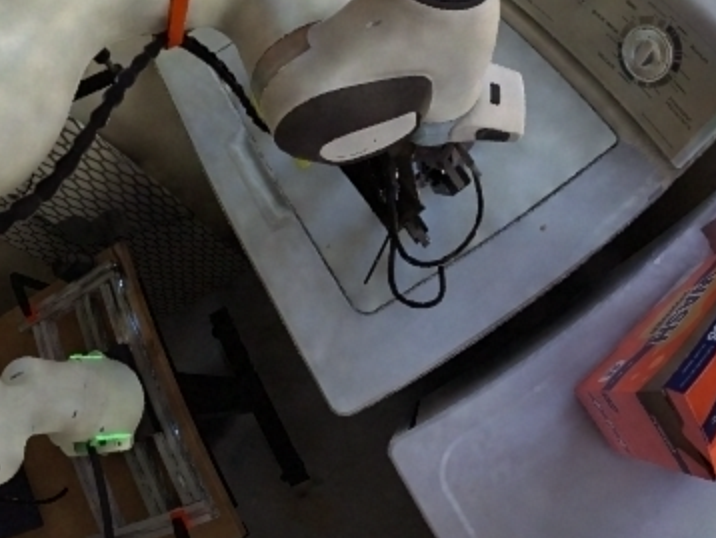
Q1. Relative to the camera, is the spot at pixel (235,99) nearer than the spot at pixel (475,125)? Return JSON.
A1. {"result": false}

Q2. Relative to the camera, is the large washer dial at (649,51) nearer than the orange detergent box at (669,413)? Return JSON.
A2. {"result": false}

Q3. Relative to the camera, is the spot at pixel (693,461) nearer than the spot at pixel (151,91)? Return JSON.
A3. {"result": true}

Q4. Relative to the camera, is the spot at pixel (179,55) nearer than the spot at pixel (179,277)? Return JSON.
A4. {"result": true}

